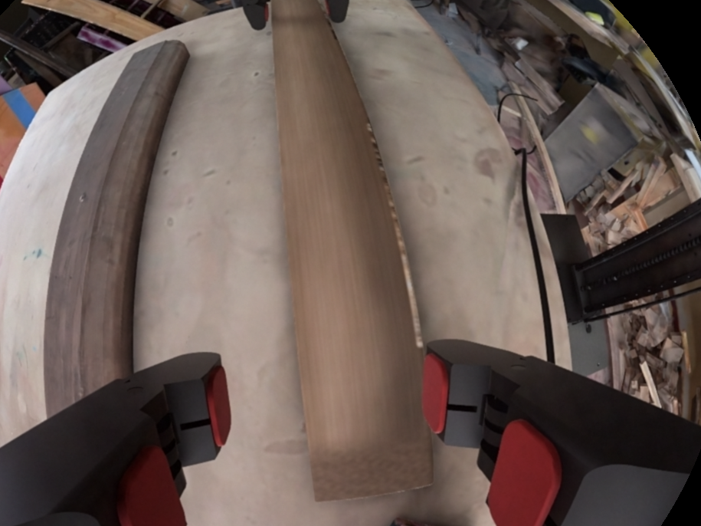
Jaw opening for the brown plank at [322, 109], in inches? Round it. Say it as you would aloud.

Four inches

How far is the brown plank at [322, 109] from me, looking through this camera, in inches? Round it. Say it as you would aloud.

Ten inches

